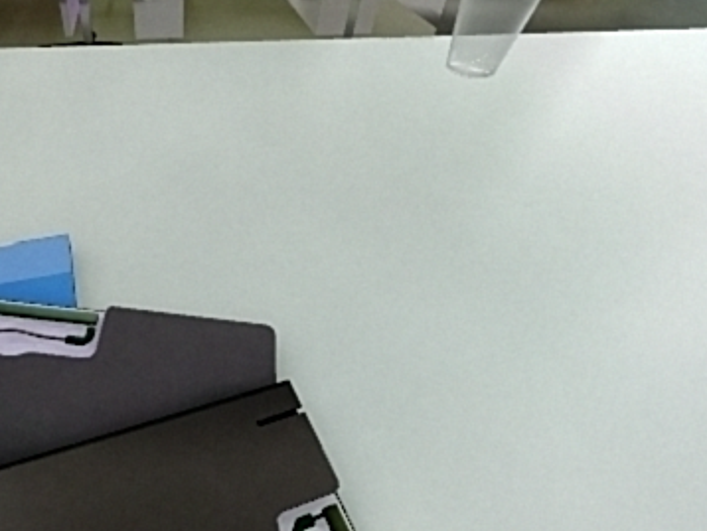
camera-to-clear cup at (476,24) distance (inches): 26.2
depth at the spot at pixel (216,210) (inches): 15.7
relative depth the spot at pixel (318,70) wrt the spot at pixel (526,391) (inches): 12.2
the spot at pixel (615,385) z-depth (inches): 14.7
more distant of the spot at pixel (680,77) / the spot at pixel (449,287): spot at pixel (680,77)
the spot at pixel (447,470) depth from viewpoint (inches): 11.6
